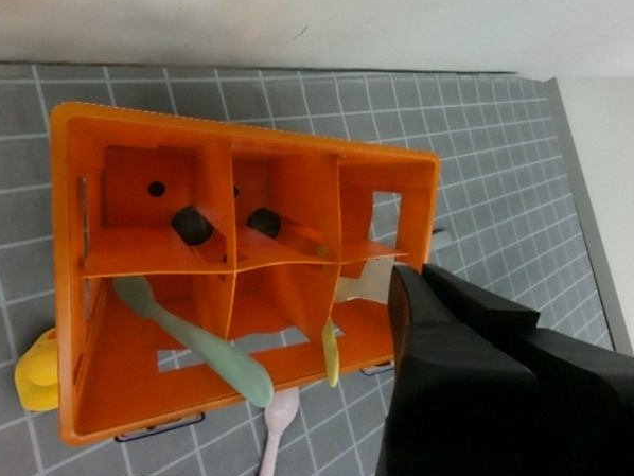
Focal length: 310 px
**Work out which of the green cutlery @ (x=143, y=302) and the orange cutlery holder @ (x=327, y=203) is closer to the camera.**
orange cutlery holder

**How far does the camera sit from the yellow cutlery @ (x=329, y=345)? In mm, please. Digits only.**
176

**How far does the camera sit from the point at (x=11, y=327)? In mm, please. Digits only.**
199

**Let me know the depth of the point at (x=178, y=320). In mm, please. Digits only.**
177

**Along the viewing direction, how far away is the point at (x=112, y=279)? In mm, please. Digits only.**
223

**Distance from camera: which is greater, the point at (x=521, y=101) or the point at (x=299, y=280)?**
point at (x=521, y=101)

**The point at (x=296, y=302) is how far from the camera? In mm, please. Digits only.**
227

